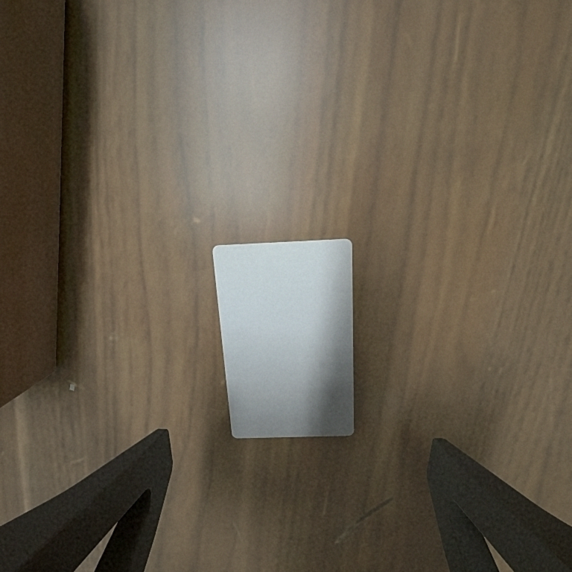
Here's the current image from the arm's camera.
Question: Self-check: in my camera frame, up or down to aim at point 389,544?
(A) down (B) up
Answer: A

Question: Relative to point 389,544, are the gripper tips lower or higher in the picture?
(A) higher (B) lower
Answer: A

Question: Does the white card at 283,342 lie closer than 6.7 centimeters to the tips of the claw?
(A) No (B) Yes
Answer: B

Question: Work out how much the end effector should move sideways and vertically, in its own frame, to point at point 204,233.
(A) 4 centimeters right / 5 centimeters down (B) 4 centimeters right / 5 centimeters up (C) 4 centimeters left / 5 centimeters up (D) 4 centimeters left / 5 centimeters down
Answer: C

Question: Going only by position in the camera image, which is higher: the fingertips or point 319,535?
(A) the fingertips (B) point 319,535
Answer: A

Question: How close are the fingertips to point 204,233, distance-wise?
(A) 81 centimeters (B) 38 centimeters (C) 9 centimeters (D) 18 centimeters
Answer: C

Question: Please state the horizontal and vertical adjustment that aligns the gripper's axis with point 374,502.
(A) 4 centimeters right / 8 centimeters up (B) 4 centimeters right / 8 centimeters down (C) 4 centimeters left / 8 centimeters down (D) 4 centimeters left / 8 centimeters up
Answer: B

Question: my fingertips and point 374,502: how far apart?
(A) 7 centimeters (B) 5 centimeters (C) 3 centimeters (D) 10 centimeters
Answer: D

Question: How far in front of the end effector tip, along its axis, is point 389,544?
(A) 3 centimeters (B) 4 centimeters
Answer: B

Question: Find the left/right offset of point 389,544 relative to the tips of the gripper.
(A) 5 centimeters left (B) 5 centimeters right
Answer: B

